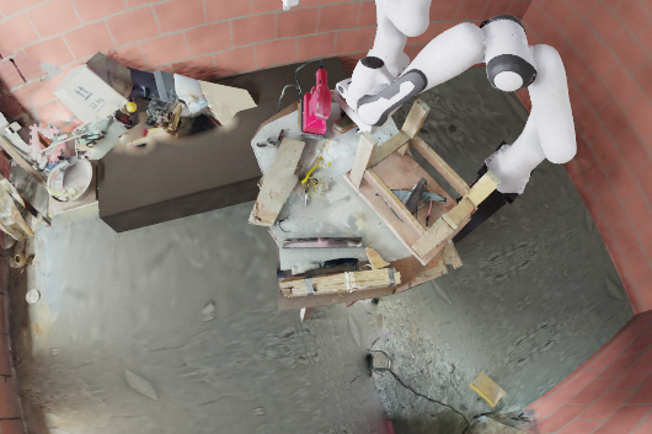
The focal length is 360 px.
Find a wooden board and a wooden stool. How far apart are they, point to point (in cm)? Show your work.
Wooden board: pixel (283, 173), depth: about 113.2 cm
Wooden stool: pixel (363, 178), depth: about 108.6 cm
Difference in the image plane: about 25.0 cm
Depth difference = 113.2 - 108.6 = 4.6 cm
Total distance = sqrt(difference in the image plane^2 + depth difference^2) = sqrt(25.0^2 + 4.6^2) = 25.4 cm
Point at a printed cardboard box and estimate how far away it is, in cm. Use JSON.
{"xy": [105, 84], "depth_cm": 154.5}
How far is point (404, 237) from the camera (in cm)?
106.6
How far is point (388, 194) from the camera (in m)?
1.001
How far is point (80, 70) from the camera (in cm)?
145.2
